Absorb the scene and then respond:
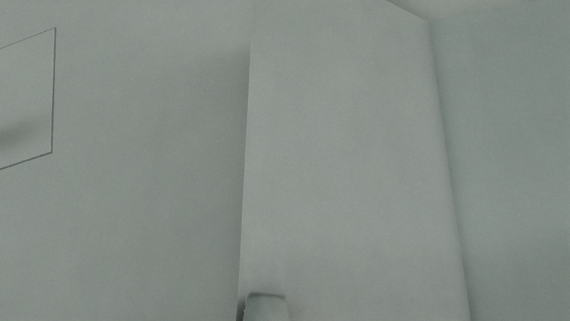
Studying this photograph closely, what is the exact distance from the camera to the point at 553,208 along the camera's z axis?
14.9 cm

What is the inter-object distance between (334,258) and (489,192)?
0.194 ft

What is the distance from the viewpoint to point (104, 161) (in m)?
0.207

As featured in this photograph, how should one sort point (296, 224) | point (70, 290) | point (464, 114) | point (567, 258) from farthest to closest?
point (70, 290) → point (464, 114) → point (567, 258) → point (296, 224)

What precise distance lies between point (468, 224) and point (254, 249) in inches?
2.85

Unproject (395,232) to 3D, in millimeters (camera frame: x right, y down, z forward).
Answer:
(28, 19, 139)

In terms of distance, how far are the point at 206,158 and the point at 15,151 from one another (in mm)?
88

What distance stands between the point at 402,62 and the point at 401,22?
0.053 ft

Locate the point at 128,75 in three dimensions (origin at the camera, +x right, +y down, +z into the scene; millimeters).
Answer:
(-64, -35, 221)

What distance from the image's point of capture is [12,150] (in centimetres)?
22.4

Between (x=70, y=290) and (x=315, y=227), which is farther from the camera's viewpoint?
(x=70, y=290)

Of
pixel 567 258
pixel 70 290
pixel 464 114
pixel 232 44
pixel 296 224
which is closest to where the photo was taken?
pixel 296 224

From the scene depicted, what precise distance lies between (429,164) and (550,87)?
44 mm

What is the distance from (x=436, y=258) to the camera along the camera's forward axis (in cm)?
14.5

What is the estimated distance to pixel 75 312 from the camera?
186 millimetres

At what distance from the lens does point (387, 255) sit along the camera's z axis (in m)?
0.135

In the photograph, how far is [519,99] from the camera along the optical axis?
0.540 feet

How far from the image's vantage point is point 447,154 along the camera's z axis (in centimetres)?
16.5

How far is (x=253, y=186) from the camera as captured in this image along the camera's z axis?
0.117 metres

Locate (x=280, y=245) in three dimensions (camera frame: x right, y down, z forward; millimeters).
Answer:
(-1, 18, 114)

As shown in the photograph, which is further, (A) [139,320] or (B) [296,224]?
(A) [139,320]

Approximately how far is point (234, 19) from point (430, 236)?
0.388ft
